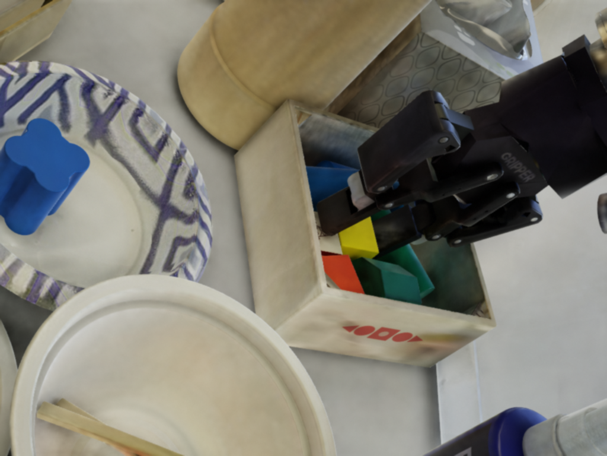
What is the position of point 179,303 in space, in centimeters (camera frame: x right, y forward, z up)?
(-5.8, 43.8, -3.5)

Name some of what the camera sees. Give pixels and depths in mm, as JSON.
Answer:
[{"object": "chopstick", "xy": [88, 430], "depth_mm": 406}, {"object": "blue block", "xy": [45, 180], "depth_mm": 440}]

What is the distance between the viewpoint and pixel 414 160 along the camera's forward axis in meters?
0.477

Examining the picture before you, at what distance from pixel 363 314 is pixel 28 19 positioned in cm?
23.8

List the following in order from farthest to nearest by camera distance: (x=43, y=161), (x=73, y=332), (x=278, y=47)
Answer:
(x=278, y=47)
(x=43, y=161)
(x=73, y=332)

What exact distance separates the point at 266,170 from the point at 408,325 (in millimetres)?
123

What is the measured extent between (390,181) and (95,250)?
0.521 feet

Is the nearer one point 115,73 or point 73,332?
point 73,332

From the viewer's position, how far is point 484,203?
523mm

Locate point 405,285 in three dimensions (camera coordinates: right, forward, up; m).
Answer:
(0.060, 0.551, -0.034)

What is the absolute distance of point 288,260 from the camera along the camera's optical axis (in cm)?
51.5

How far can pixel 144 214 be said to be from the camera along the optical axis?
515 mm

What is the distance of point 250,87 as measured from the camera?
55.2 cm

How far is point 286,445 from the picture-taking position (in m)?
0.445

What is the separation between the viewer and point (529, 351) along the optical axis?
1.943 ft

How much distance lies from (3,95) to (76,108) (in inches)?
1.73

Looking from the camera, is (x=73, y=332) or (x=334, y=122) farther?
(x=334, y=122)

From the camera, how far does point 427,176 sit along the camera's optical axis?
1.655 feet
